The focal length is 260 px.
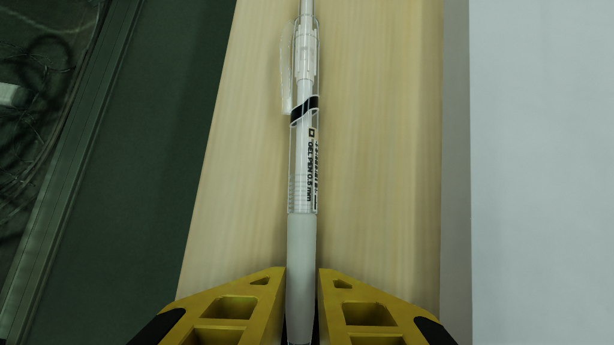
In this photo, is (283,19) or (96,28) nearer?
(283,19)

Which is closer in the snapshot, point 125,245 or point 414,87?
point 414,87

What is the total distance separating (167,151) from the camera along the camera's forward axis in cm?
76.2

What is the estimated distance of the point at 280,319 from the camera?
8.1 centimetres

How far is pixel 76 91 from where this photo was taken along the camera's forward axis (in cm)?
78.4

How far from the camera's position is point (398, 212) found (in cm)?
10.5

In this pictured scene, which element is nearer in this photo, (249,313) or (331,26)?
(249,313)

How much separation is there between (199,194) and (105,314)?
2.687 ft

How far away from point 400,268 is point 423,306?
0.051ft

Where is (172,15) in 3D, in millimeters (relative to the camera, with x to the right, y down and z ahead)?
(-433, -505, 853)

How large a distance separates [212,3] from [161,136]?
1.547 ft

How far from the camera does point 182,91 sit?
2.624ft

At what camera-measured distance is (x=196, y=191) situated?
739 millimetres

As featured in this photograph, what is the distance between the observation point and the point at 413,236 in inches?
4.06

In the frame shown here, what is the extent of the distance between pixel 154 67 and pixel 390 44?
35.46 inches

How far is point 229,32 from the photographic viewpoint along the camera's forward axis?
84.2 centimetres

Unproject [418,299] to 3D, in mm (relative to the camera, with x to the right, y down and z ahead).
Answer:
(42, 47, 98)
